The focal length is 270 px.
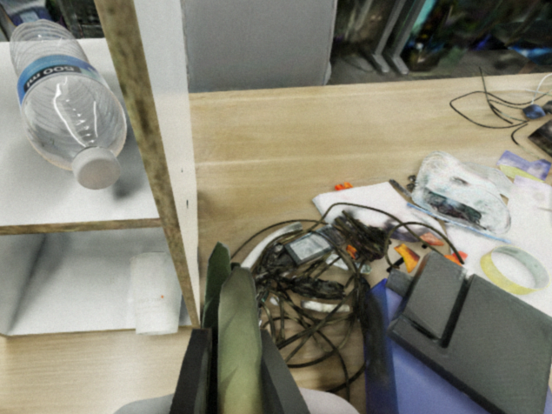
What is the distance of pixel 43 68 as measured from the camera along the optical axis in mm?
139

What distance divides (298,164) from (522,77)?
2.921 ft

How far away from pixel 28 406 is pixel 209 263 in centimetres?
44.3

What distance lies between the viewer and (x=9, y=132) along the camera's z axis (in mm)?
181

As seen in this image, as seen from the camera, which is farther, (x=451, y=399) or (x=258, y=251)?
(x=258, y=251)

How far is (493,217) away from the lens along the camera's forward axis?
0.668 m

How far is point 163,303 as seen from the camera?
345 mm

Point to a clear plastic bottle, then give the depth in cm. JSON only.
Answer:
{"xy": [65, 94], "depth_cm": 13.1}

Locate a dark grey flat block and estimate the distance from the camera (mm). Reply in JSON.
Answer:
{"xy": [512, 352], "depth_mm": 398}

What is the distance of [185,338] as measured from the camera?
398mm

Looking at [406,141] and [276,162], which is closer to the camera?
[276,162]

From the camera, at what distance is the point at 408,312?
0.399 m

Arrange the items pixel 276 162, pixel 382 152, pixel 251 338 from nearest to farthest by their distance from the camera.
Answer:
pixel 251 338 < pixel 276 162 < pixel 382 152

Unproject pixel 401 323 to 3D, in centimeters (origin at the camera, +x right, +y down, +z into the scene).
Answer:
(14.1, 14.6, 38.8)

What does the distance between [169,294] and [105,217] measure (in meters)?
0.238

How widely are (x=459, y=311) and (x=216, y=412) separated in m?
0.428

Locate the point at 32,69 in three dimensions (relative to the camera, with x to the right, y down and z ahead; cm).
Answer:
(-16.2, -9.2, 13.9)

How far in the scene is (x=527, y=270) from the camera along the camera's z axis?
0.614m

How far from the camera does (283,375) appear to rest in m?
0.068
